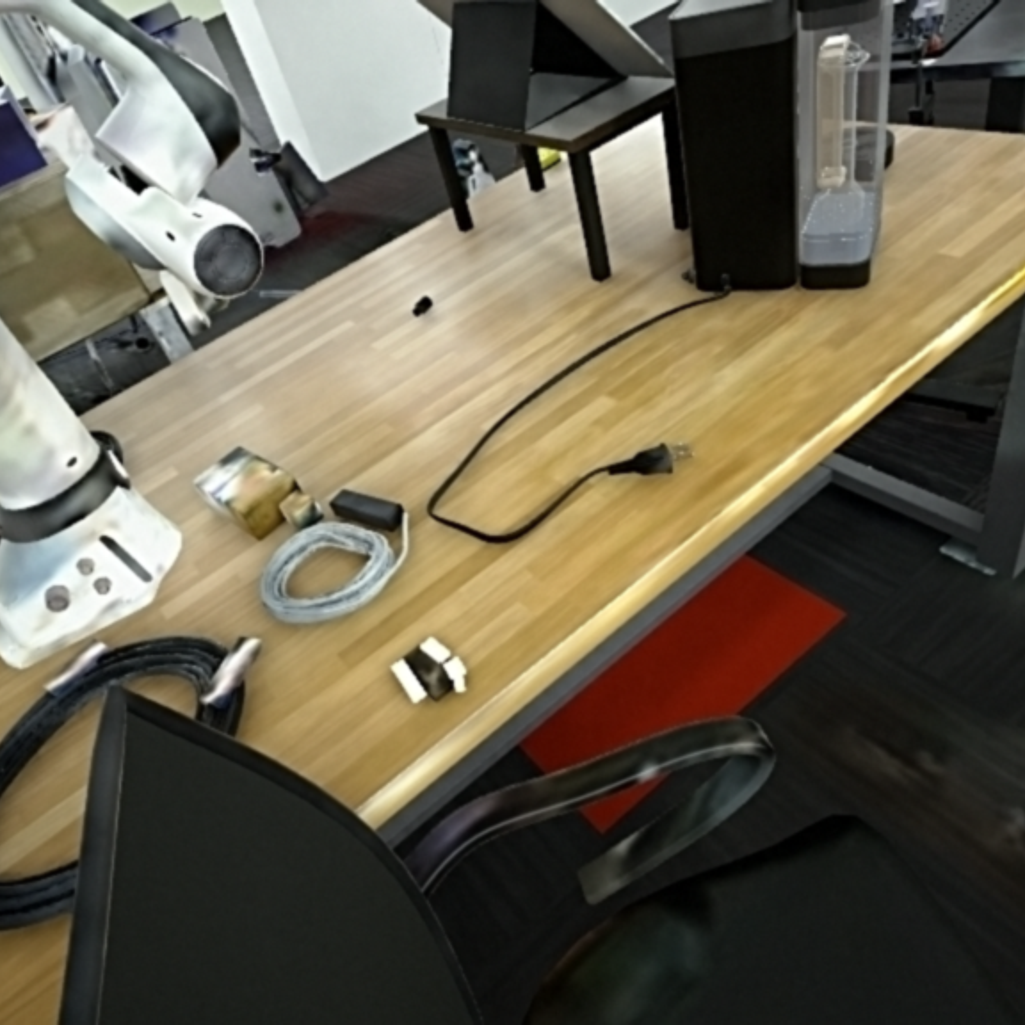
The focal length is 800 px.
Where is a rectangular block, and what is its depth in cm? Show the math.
Position in the image: (250, 508)
Edges: (227, 519), (266, 460)
Size in the image = sqrt((266 - 227)^2 + (519 - 460)^2) = 71 px
True size: about 7.9 cm
Distance = focal length * true size / size in the image = 800 * 7.9 / 71 = 89.0 cm
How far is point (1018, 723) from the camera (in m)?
1.24
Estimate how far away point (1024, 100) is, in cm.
208.2
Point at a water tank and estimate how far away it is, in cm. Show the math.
Position in the image: (828, 155)
Edges: (845, 5), (845, 266)
Size in the image = 266 - 5 = 261 px
True size: about 25.9 cm
Distance = focal length * true size / size in the image = 800 * 25.9 / 261 = 79.4 cm
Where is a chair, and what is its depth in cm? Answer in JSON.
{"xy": [178, 846], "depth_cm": 42.8}
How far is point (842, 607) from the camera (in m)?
1.48
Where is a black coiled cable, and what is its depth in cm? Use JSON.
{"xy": [36, 906], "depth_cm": 60.5}
